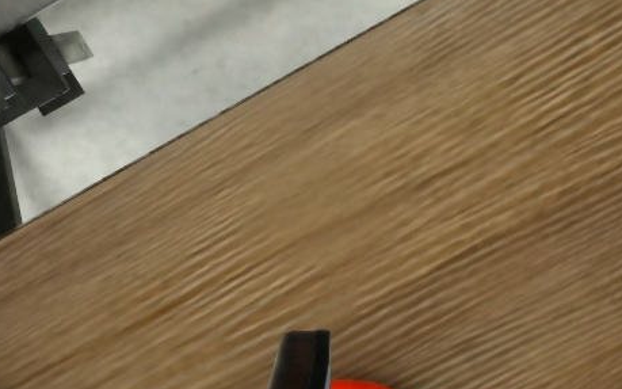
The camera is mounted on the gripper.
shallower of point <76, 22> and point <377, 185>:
point <377, 185>
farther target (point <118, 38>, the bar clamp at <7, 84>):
point <118, 38>
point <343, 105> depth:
20.3 inches
